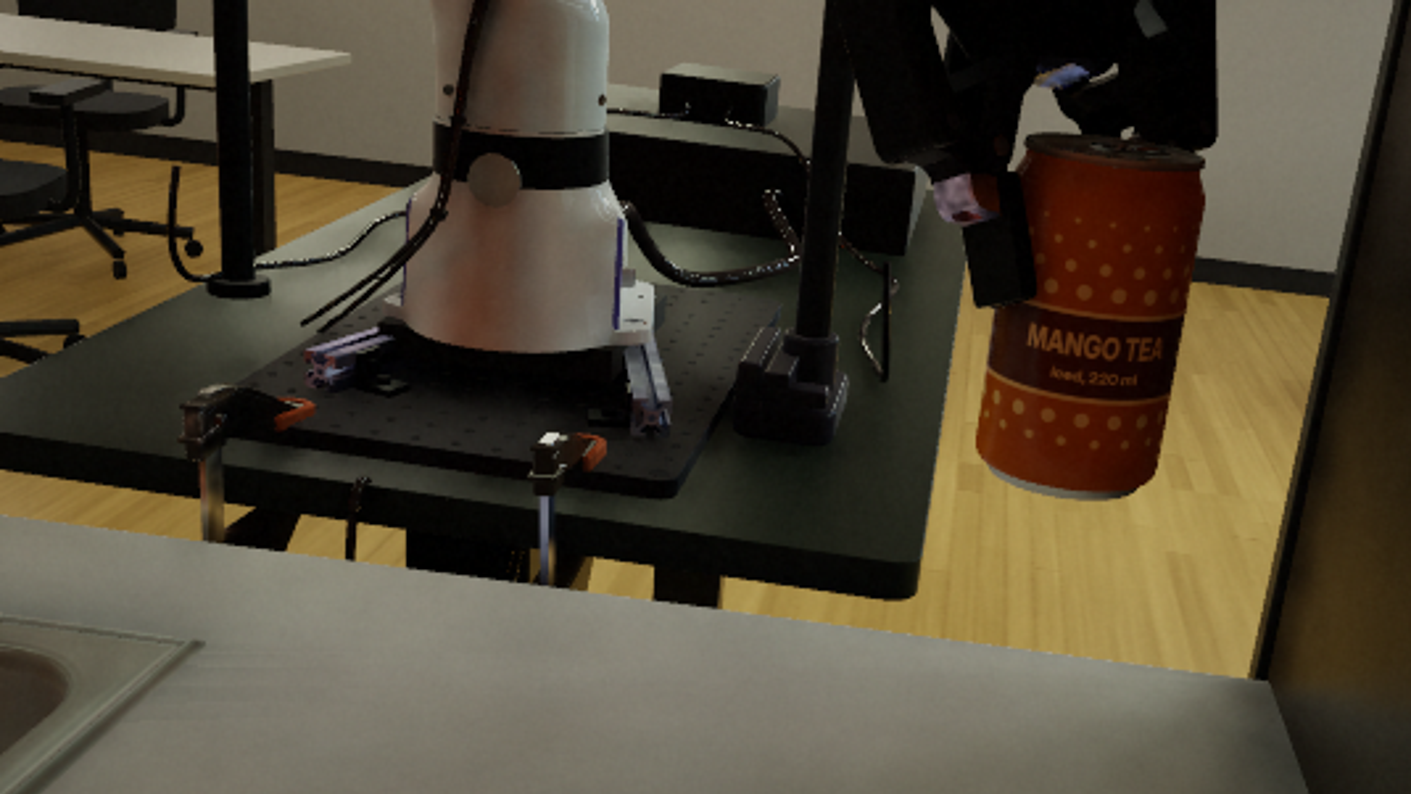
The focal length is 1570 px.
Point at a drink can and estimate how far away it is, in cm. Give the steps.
Position in the image: (1043, 391)
Edges: (1060, 497), (1118, 137)
Span in the image = √((1118 − 1060)² + (497 − 137)²) = 365 px
True span ≈ 10.7 cm
Depth = focal length × true span / span in the image = 1570 × 10.7 / 365 = 46.0 cm
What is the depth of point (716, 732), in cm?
71.5
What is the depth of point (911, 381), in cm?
123.0
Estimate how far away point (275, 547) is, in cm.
96.4
